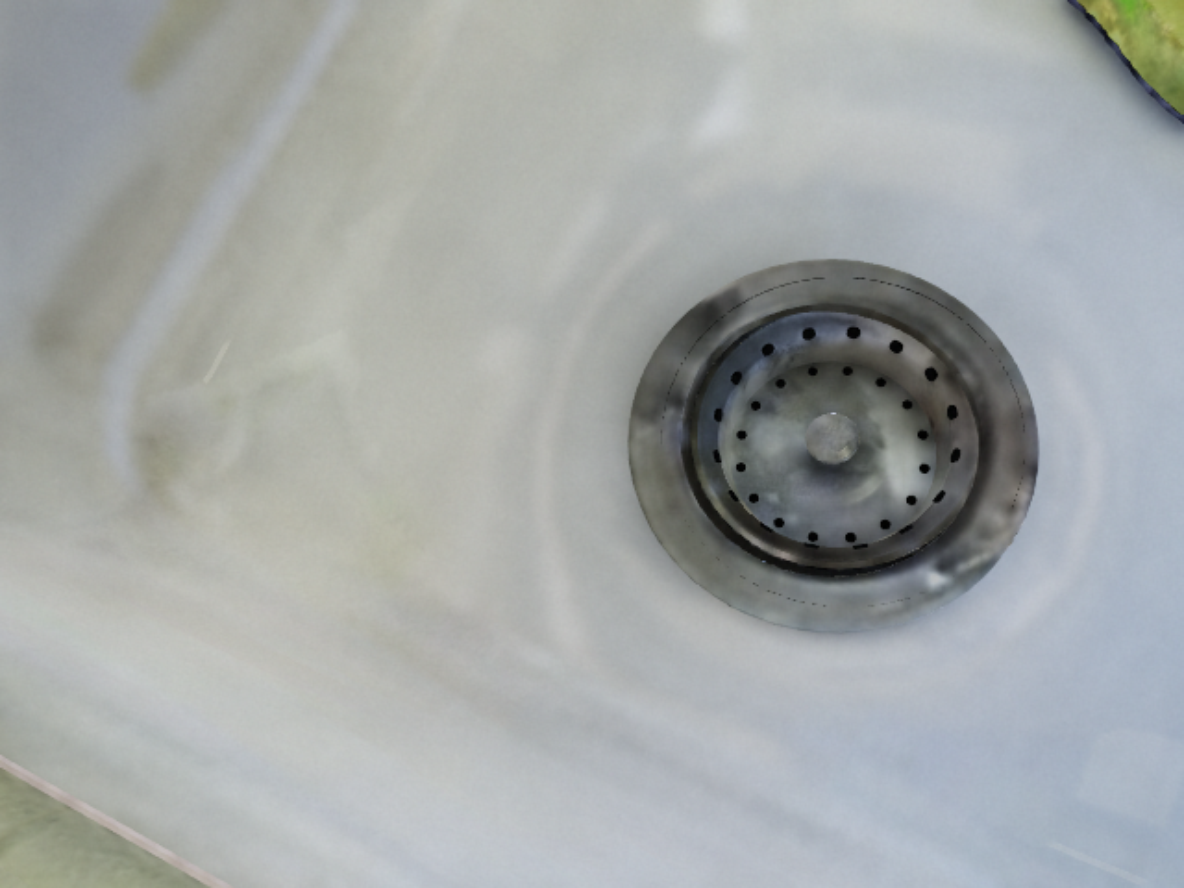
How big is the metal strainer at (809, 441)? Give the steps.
True size ~ 8.1 cm
Edges: (690, 441), (978, 441)
Apparent size = 978 - 690 = 288 px
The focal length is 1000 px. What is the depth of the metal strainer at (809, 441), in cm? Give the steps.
Distance from the camera = focal length * true size / apparent size = 1000 * 8.1 / 288 = 28.1 cm
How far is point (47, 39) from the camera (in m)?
0.261
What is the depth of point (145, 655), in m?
0.156
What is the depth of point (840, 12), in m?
0.329
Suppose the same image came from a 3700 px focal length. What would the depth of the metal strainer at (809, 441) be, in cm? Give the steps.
Distance from the camera = focal length * true size / apparent size = 3700 * 8.1 / 288 = 104.1 cm
